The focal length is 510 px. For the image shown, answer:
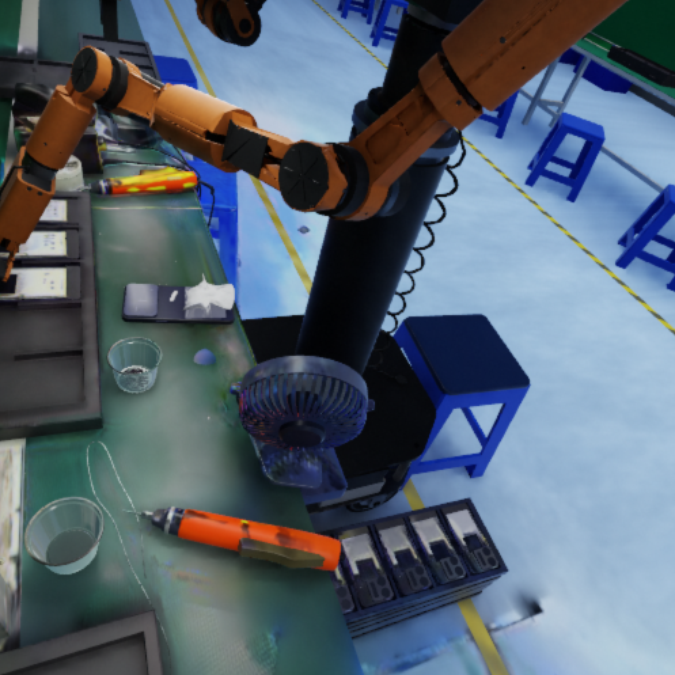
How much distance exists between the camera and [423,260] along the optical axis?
3.241 ft

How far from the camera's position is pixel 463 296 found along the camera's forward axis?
2.27 meters

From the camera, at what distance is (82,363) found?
65.3 centimetres

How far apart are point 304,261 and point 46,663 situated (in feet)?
6.09

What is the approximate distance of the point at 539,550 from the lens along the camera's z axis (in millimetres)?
1446

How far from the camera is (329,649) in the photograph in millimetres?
498

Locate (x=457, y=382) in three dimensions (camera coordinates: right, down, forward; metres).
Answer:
(0.295, 0.111, 1.252)

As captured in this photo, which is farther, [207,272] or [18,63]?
[18,63]

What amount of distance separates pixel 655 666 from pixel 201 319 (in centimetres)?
143.0

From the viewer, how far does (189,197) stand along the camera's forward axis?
3.321 feet

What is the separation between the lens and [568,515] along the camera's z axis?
155.6cm

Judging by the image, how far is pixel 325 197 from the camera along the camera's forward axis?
420 mm

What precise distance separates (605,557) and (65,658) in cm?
150.5

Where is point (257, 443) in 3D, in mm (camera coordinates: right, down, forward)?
(-100, 132, 629)

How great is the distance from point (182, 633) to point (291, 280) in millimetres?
1664

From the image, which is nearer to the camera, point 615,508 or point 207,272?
point 207,272

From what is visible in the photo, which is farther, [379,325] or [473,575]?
[473,575]
